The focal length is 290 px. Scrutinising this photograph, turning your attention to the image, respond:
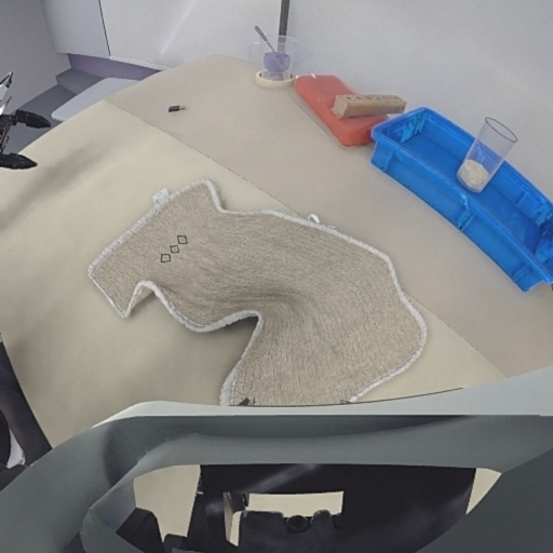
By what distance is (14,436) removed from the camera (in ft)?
0.67

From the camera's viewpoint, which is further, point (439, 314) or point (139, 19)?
point (139, 19)

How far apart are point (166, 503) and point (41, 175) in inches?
22.40

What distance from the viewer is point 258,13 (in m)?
0.70

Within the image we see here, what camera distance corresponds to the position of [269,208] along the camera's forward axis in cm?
35.7

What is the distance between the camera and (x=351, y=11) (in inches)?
18.06

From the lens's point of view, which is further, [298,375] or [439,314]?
[439,314]

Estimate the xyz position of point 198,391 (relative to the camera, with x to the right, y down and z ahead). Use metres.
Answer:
(-0.073, 0.107, 0.246)

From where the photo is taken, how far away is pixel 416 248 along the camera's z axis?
346mm

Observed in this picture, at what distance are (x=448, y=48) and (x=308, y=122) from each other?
0.39 meters

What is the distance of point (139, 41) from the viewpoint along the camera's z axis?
117.0 cm

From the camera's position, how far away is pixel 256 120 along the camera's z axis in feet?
1.57

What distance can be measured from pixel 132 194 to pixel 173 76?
491 millimetres

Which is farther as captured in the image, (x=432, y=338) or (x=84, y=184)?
(x=84, y=184)

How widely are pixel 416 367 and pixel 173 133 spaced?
0.52m

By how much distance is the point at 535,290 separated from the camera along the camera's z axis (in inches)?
12.94

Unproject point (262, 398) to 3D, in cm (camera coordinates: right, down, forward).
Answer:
(-1.2, 10.8, 23.8)
